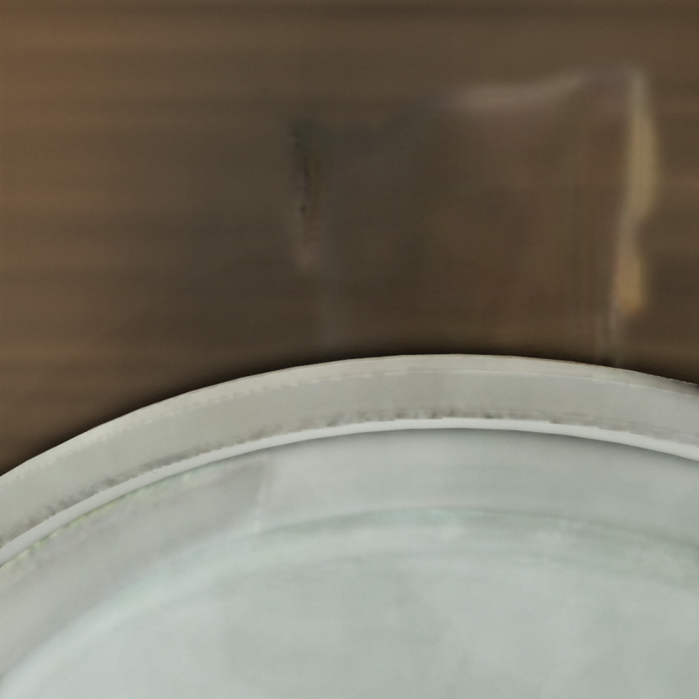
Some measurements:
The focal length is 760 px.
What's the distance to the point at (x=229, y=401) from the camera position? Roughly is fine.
around 0.13m
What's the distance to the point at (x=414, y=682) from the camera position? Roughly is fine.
around 0.14m
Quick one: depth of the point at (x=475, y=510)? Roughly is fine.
around 0.14m
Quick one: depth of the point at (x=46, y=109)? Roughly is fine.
around 0.15m
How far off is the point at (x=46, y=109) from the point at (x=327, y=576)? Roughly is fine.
around 0.10m
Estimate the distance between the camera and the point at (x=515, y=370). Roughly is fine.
around 0.13m
